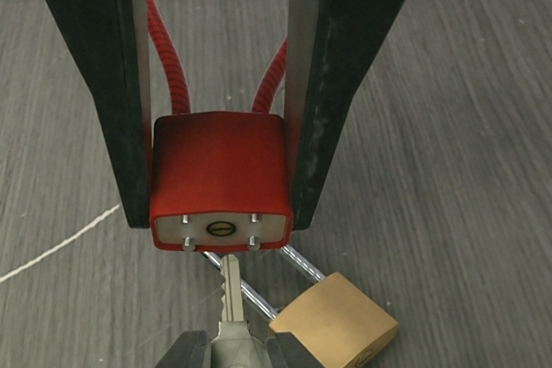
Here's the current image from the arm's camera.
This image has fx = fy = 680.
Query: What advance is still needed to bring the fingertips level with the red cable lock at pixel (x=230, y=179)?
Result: Still 3.5 centimetres.
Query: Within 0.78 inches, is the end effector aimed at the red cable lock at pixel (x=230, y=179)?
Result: Yep.
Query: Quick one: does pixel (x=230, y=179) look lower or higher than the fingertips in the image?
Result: Pixel (x=230, y=179) is higher in the image.
